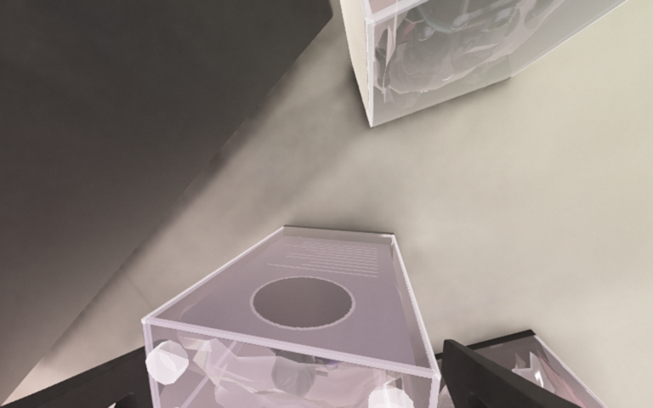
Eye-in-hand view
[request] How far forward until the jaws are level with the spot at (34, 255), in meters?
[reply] 0.021
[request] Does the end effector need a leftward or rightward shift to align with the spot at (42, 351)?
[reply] left
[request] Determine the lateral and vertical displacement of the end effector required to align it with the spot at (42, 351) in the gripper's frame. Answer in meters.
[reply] left: 0.239; down: 0.089
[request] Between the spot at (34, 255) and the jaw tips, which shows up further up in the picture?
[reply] the spot at (34, 255)
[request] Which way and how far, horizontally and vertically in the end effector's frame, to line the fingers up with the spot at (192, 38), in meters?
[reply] left: 0.035; up: 0.108
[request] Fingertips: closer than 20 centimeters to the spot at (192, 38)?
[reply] yes
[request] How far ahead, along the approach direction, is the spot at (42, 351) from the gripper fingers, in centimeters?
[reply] 9.8
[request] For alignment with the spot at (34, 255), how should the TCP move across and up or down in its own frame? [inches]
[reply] left: 4.7; up: 1.2
